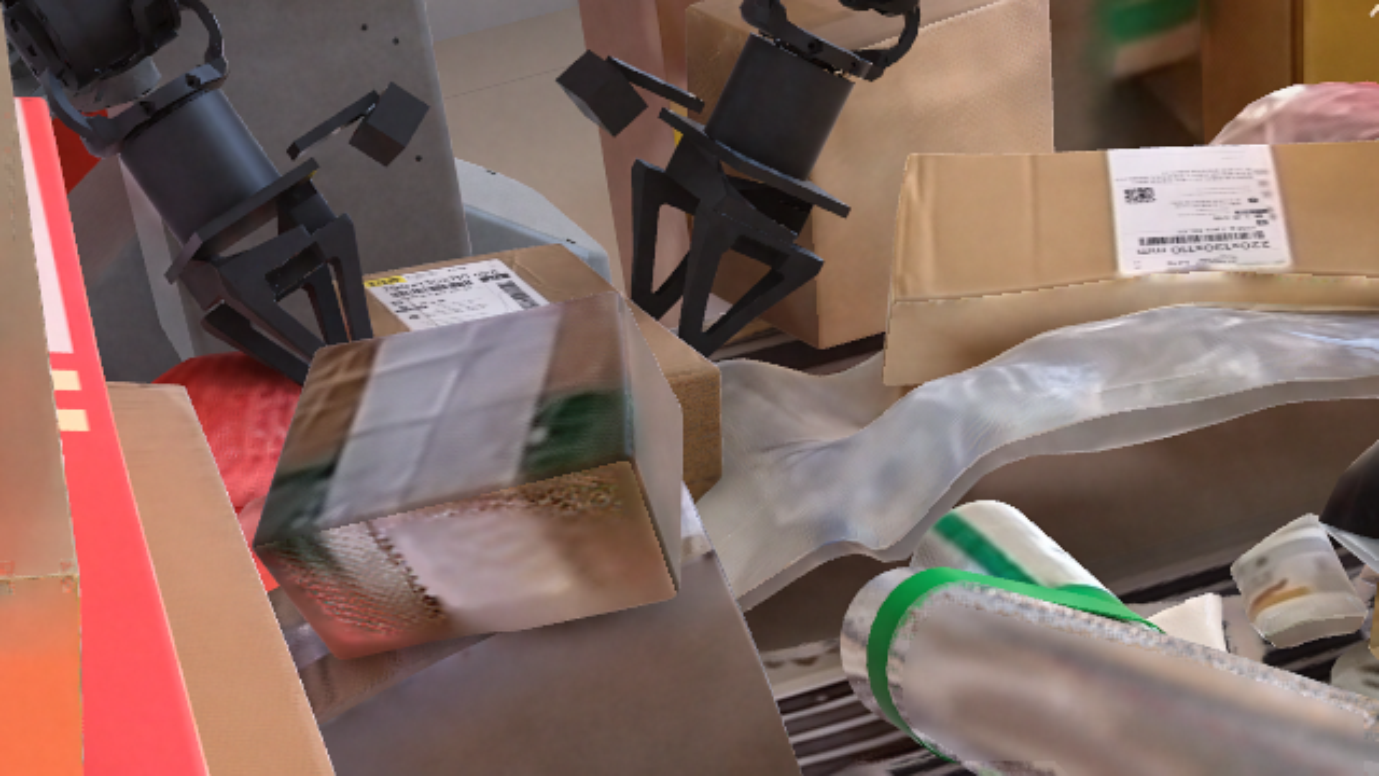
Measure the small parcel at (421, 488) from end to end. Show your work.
Real size ≈ 16.2 cm
Edges: (258, 520), (682, 437)
Apparent size = √((682 − 258)² + (520 − 437)²) = 432 px
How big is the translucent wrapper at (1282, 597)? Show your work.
Real size ≈ 4.7 cm
Edges: (1247, 617), (1341, 566)
Apparent size = √((1341 − 1247)² + (617 − 566)²) = 107 px
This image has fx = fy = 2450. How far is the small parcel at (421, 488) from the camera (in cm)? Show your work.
Depth = focal length × real size / apparent size = 2450 × 16.2 / 432 = 91.9 cm
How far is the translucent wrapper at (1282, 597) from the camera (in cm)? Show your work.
Depth = focal length × real size / apparent size = 2450 × 4.7 / 107 = 107.6 cm
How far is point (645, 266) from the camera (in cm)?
123.5
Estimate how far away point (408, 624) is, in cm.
90.0
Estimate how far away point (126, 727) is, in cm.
41.2
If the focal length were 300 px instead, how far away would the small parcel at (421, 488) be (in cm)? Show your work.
Depth = focal length × real size / apparent size = 300 × 16.2 / 432 = 11.2 cm
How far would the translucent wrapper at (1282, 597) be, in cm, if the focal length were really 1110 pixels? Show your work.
Depth = focal length × real size / apparent size = 1110 × 4.7 / 107 = 48.8 cm
